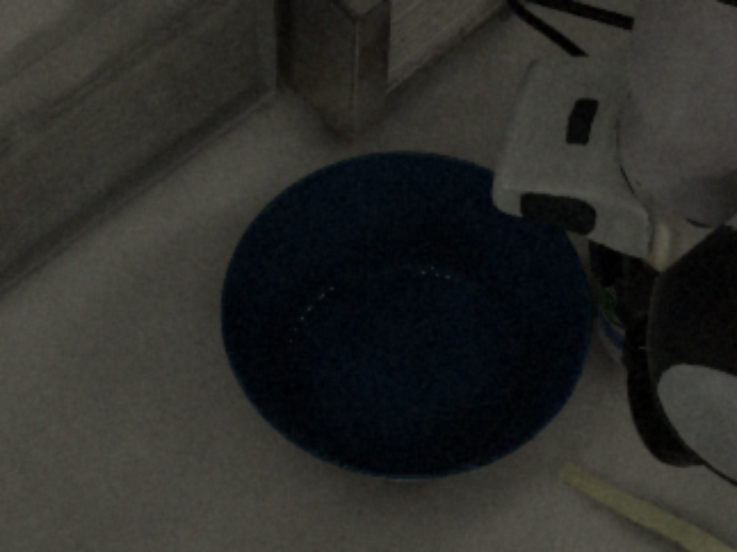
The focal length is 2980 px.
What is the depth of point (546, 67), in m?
1.160
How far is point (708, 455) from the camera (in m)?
1.016
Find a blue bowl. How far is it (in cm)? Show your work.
Location: (491, 341)
Opposite edges: (267, 203), (540, 430)
Apparent size = sqrt((540 - 267)^2 + (430 - 203)^2) = 355 px
True size: about 17.3 cm
Distance = focal length * true size / apparent size = 2980 * 17.3 / 355 = 145.2 cm
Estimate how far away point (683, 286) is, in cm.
99.4
